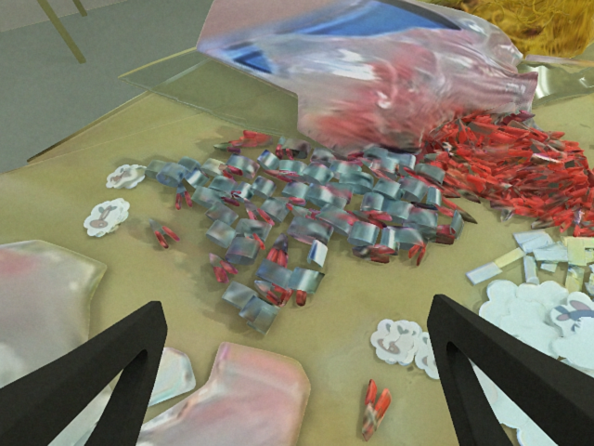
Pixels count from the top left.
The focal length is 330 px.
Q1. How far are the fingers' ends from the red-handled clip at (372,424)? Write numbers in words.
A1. Seventeen centimetres.

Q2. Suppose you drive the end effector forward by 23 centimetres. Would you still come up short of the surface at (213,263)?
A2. No.

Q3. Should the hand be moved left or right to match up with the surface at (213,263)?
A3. Left.

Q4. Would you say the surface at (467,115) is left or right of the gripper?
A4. Right.

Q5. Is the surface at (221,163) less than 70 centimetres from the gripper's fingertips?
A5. Yes.

